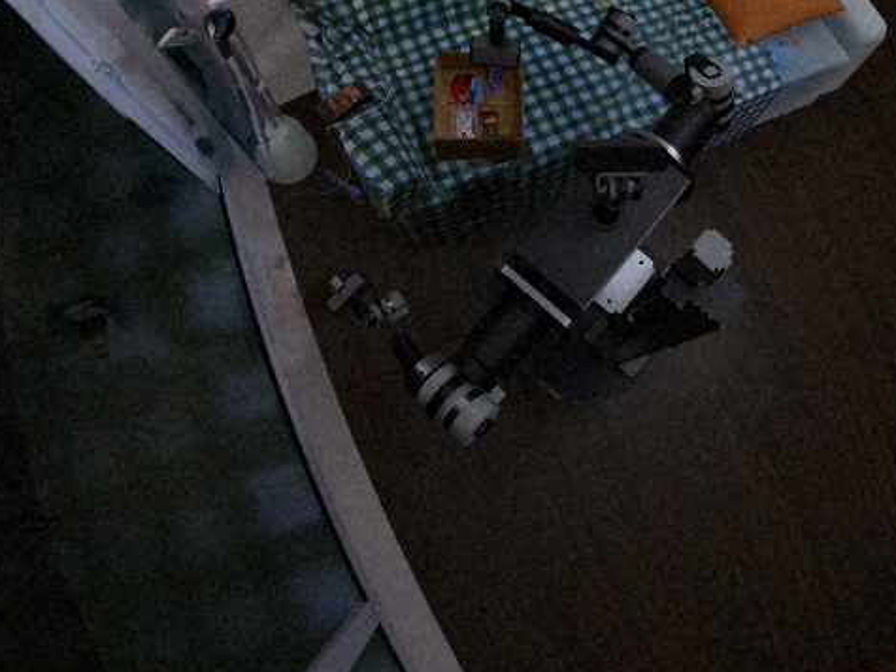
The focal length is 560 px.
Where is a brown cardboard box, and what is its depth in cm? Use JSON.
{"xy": [514, 108], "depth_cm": 170.8}
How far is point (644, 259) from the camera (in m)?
1.23
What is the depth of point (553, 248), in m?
0.98
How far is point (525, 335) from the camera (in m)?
1.01
